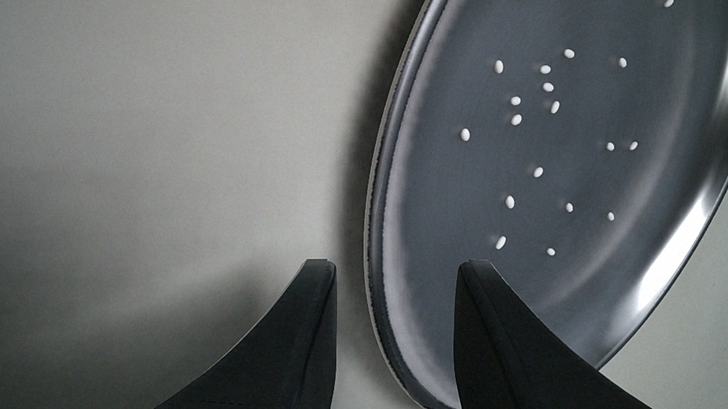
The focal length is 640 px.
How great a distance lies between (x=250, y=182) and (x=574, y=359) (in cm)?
7.8

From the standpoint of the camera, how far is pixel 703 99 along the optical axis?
252 mm

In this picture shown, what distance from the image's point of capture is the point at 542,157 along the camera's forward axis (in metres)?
0.202

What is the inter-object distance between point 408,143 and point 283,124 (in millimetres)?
36

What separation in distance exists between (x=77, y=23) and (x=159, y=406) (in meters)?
0.066

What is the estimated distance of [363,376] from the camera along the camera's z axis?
18.8 cm

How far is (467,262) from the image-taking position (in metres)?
0.120

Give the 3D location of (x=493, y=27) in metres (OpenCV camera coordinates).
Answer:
(0.034, -0.046, 0.166)

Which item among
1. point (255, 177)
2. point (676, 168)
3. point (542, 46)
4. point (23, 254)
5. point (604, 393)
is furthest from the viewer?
point (676, 168)

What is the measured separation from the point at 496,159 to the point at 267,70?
83 millimetres

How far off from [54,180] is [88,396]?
0.049 meters

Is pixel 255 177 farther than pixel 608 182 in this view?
No

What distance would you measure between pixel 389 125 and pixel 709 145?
0.186 metres

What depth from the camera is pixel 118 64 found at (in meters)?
0.112

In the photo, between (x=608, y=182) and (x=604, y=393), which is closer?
(x=604, y=393)

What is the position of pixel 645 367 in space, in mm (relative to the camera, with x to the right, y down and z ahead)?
(147, 85, 334)

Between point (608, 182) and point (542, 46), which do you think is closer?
point (542, 46)

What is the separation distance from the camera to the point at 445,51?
0.514 ft

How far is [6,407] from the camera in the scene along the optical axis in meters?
0.122

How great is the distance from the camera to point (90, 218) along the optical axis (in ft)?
0.391

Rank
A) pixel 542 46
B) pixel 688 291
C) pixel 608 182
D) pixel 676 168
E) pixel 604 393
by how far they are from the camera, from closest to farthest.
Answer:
pixel 604 393 < pixel 542 46 < pixel 608 182 < pixel 676 168 < pixel 688 291

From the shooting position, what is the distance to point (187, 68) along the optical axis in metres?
0.120

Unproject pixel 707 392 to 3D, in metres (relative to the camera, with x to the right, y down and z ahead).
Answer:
(0.228, 0.125, 0.425)
